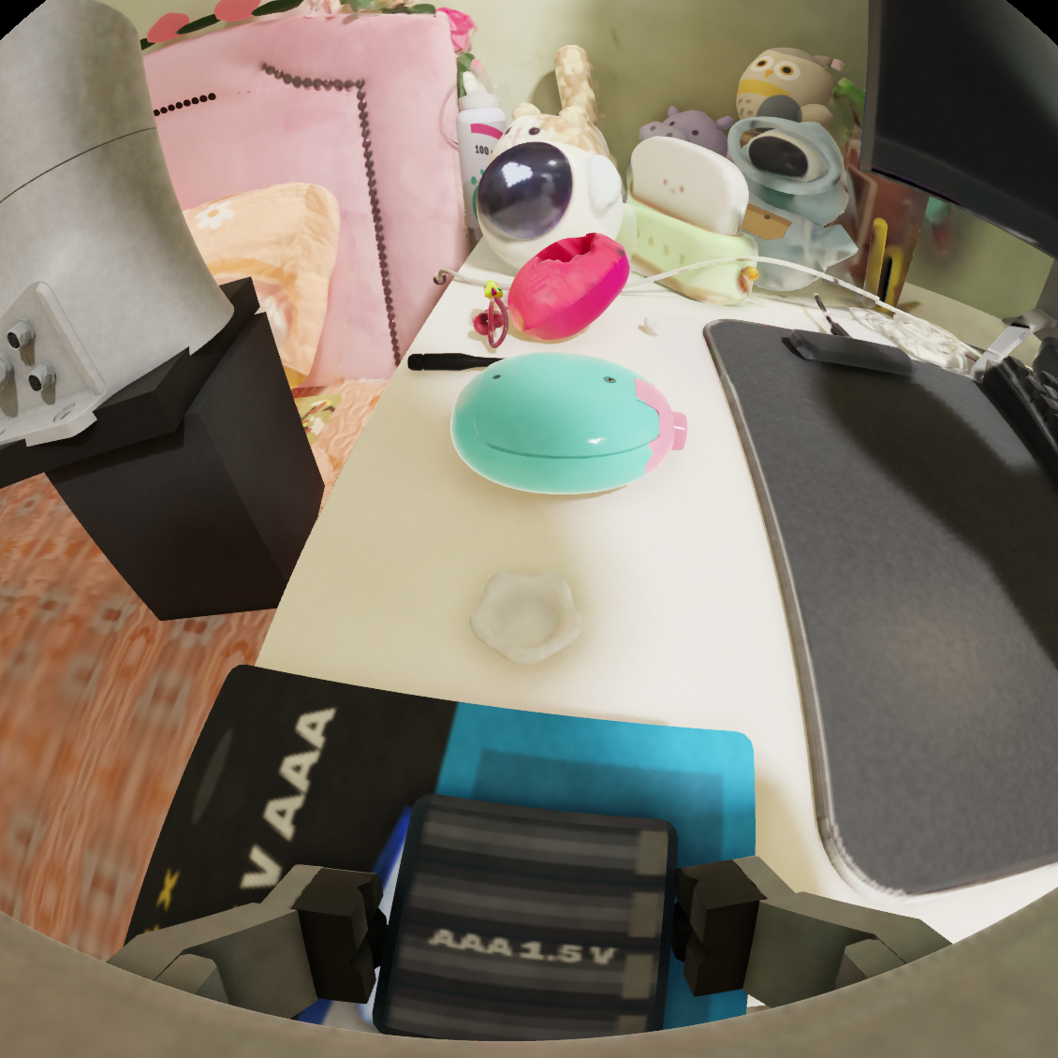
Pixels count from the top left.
What's the minimum gripper opening that fits around the small flower shaped dish at (551, 617)? Answer in a sentence.
Answer: A gripper closing on the small flower shaped dish at (551, 617) needs an opening of about 1.1 in.
Depth of the small flower shaped dish at (551, 617) from the viewer? Answer in a sentence.
Answer: The estimated depth of the small flower shaped dish at (551, 617) from the camera is 5.7 in.
Please tell me the depth of the pink-red oval shell at (536, 295) as seen from the camera. Answer in a sentence.
Answer: The image puts the pink-red oval shell at (536, 295) at a depth of 9.0 in.
